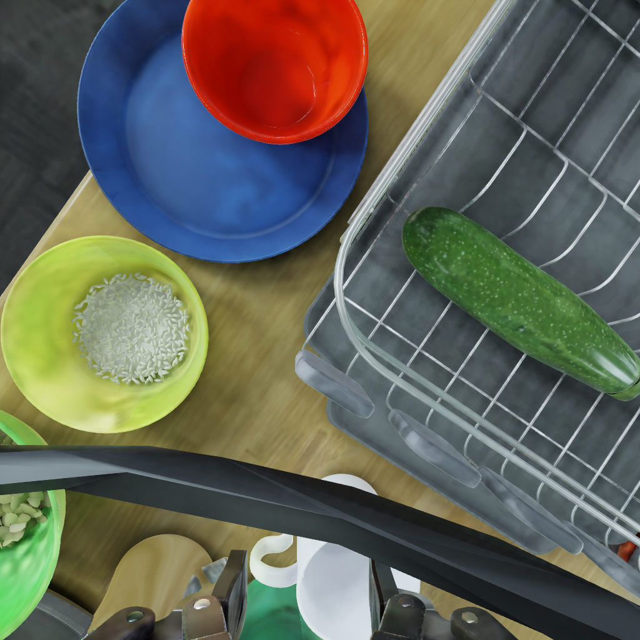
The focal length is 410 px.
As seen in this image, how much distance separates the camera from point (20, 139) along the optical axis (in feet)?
3.198

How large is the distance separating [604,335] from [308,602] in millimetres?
232

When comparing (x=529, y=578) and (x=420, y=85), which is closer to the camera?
(x=529, y=578)

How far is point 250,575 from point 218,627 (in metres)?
0.225

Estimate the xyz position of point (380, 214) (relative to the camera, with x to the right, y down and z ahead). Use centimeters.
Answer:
(4.0, -7.1, 27.7)

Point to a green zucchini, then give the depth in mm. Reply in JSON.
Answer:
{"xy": [447, 252], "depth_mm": 220}

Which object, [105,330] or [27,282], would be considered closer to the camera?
[27,282]

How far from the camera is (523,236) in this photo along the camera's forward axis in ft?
0.939

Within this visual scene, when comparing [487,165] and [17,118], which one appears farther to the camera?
[17,118]

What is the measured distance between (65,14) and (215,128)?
40.77 inches

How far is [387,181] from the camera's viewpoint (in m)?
0.183

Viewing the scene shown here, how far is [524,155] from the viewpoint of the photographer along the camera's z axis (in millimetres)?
280

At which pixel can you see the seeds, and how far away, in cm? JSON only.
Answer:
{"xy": [9, 529], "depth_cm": 28.0}

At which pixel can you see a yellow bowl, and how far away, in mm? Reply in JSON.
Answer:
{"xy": [66, 267], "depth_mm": 262}

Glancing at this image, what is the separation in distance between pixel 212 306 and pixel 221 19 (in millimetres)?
183

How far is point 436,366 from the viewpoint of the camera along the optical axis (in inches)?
11.51

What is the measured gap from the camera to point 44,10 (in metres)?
0.962

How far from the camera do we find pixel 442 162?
0.277m

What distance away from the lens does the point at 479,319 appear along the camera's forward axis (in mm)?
242

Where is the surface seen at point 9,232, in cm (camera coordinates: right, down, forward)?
(-74.3, -20.8, 98.5)

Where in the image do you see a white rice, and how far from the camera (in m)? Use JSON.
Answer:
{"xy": [119, 334], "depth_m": 0.289}
